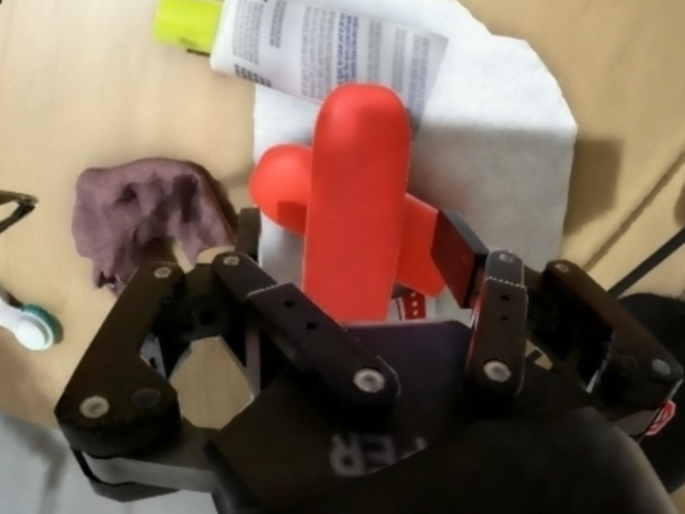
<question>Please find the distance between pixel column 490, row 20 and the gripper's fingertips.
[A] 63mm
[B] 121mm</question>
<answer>B</answer>
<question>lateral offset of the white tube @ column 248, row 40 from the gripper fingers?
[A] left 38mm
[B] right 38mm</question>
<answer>A</answer>
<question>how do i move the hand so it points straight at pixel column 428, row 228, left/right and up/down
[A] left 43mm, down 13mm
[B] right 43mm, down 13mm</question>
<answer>B</answer>
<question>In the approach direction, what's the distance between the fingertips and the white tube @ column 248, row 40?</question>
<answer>13mm</answer>
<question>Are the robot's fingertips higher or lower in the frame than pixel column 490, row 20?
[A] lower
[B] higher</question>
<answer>A</answer>
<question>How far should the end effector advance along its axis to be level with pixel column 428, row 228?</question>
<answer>21mm</answer>
